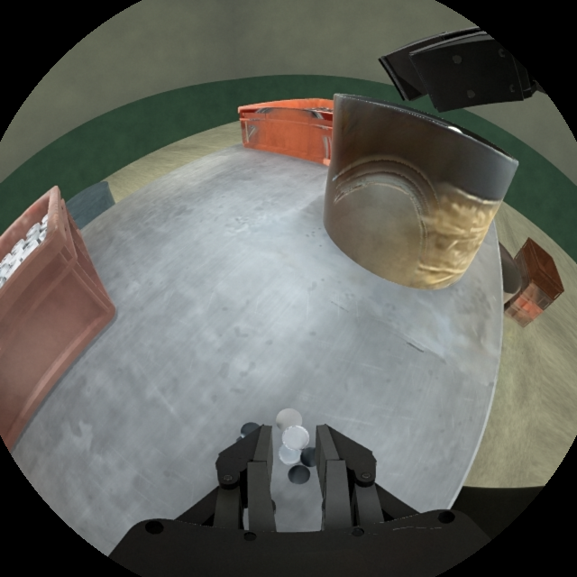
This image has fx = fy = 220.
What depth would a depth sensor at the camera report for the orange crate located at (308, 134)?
38.3 cm.
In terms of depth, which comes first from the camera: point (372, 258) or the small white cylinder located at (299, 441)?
The small white cylinder located at (299, 441).
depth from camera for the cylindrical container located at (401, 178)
14.5 cm.
